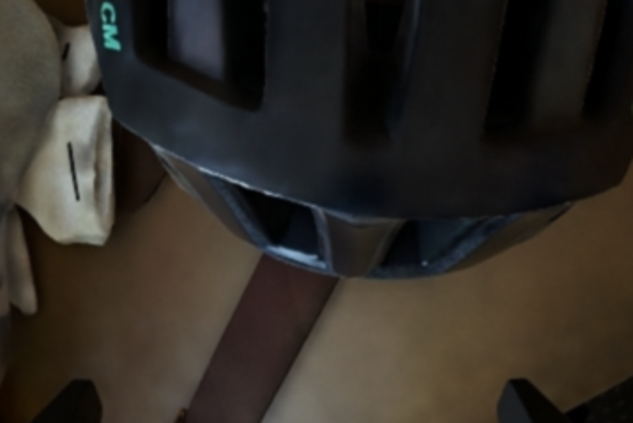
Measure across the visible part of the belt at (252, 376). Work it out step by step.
Real size ≈ 4.1 cm
Opposite edges: (212, 356), (279, 390)
Size in the image = √((279 − 212)² + (390 − 356)²) = 75 px
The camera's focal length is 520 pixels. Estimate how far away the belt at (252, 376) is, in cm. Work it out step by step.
Distance from the camera = focal length × real size / size in the image = 520 × 4.1 / 75 = 28.4 cm
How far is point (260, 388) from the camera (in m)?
0.275
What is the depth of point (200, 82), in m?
0.120
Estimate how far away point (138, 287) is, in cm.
29.1
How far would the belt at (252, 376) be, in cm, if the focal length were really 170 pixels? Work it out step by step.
Distance from the camera = focal length × real size / size in the image = 170 × 4.1 / 75 = 9.3 cm
